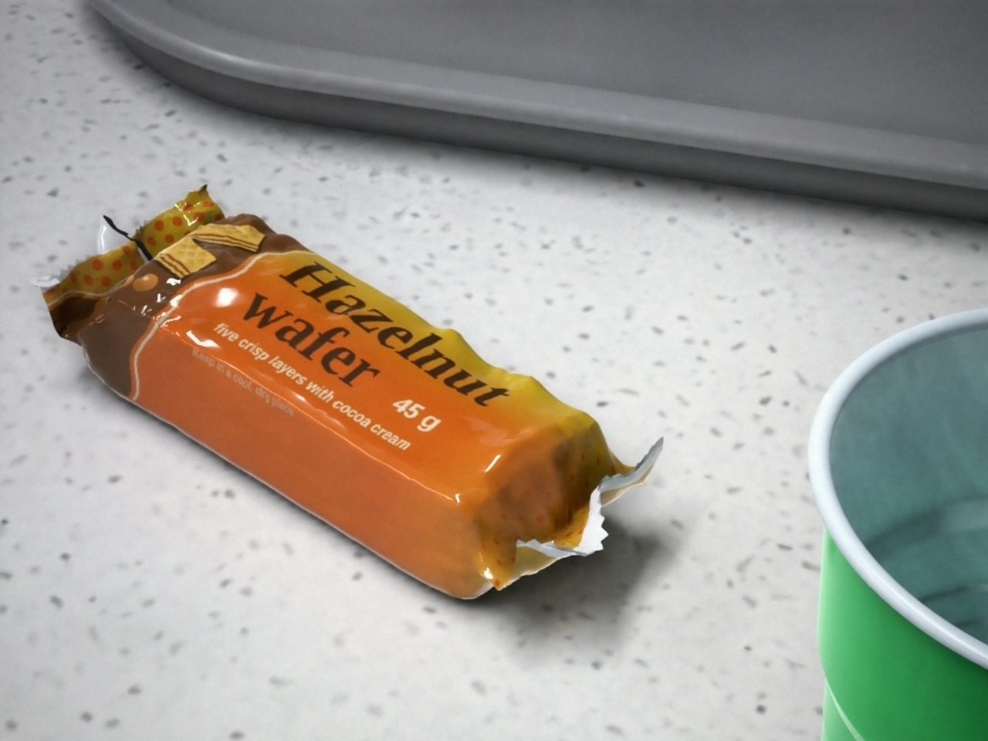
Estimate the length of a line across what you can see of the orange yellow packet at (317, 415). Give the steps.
True span ≈ 4.3 cm
Edges: (276, 491), (385, 294)
Span in pixels = √((385 - 276)² + (491 - 294)²) = 225 px
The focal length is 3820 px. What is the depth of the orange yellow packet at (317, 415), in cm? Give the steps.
Distance = focal length · true span / span in pixels = 3820 · 4.3 / 225 = 73.0 cm
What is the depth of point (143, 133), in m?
0.79
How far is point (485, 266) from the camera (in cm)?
76.2
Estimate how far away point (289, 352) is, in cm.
68.8
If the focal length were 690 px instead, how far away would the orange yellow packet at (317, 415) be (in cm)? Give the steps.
Distance = focal length · true span / span in pixels = 690 · 4.3 / 225 = 13.2 cm
